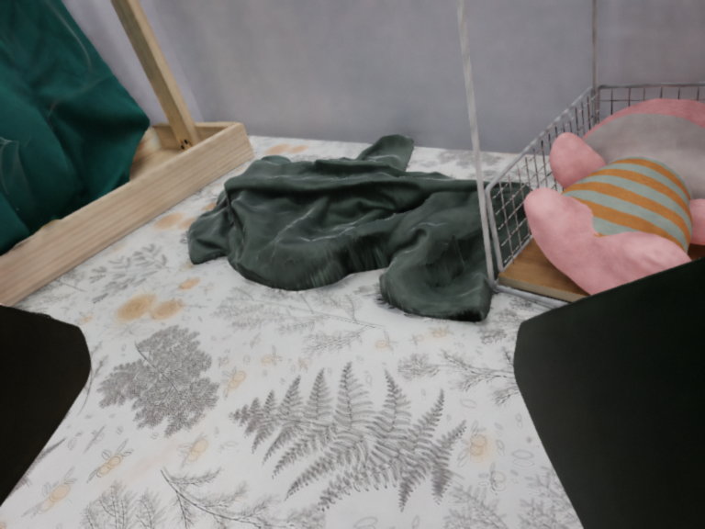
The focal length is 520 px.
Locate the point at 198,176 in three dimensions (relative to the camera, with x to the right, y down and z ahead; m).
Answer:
(-0.209, -0.119, 0.714)

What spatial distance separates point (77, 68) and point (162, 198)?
0.247m

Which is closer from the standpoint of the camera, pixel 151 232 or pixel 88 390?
pixel 88 390

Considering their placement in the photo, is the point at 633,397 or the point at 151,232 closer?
the point at 633,397

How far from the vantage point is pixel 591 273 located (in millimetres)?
323

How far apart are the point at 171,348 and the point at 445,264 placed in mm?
238

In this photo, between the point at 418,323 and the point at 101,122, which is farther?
the point at 101,122

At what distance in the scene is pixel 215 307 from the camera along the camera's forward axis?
475mm

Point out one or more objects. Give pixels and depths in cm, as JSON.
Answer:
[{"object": "dark grey crumpled garment", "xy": [421, 224], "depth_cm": 42.3}, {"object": "wooden clothes rack", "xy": [109, 219], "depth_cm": 63.6}]

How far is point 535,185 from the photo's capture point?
1.664ft

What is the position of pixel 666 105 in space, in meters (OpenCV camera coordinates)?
(0.217, -0.110, 0.363)

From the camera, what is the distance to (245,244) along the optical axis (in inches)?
19.75

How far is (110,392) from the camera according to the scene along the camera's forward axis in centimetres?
41.3

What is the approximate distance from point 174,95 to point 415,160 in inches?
15.27

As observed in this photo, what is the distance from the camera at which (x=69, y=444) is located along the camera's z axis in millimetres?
377

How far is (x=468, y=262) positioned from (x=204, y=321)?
0.233 m

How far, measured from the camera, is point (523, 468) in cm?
27.5

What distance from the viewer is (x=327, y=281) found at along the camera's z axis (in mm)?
455
